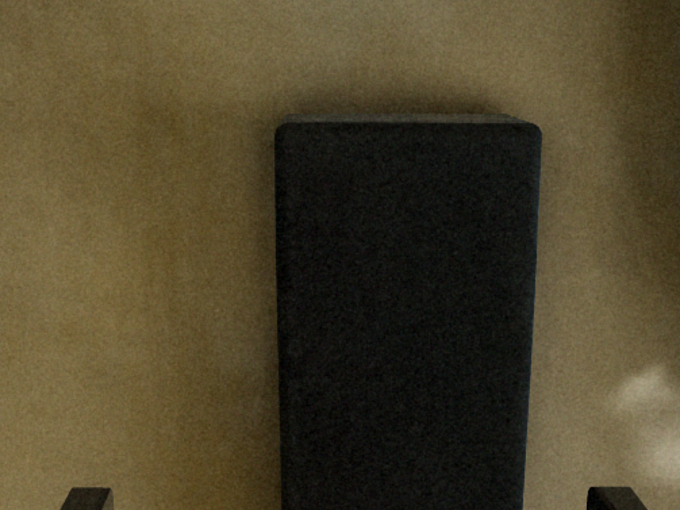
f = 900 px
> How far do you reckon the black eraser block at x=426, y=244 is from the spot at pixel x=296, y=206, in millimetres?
25
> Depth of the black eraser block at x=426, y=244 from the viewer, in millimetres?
168
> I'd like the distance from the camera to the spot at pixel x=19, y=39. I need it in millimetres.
186
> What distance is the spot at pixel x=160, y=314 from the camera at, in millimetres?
199
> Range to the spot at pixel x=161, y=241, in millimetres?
196
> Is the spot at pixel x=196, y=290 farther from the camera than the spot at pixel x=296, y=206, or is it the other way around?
spot at pixel x=196, y=290
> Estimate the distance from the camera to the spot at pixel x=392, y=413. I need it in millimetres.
175
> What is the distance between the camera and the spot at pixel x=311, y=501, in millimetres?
179
